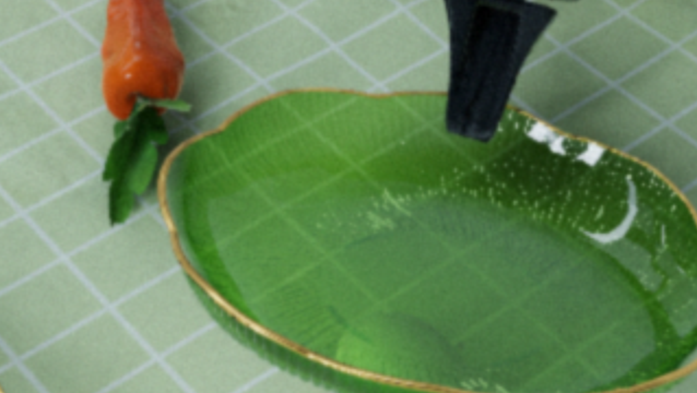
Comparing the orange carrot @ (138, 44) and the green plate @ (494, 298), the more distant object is the orange carrot.
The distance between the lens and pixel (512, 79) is seven hundred eighty-one millimetres.
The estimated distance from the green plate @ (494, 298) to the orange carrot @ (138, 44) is two hundred thirty-eight millimetres.
